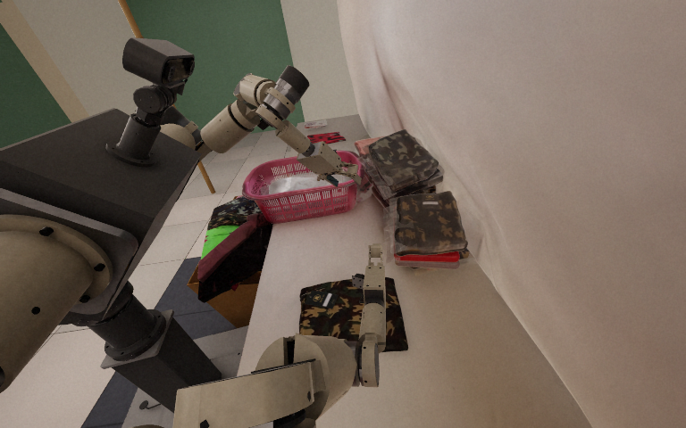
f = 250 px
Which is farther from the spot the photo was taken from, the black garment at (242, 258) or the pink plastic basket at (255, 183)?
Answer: The pink plastic basket.
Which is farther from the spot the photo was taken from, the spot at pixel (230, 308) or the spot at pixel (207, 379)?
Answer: The spot at pixel (230, 308).
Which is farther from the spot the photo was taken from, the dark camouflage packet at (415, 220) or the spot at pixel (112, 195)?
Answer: The dark camouflage packet at (415, 220).
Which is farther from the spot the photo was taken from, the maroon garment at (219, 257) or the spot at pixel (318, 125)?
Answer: The spot at pixel (318, 125).
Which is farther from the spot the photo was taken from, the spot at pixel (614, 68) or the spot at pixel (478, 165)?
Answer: The spot at pixel (478, 165).
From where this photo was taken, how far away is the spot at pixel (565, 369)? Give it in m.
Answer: 0.469 metres.
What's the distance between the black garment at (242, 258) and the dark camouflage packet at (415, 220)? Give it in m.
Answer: 0.647 metres.
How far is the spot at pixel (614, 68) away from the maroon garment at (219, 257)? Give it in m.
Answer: 1.023 metres.
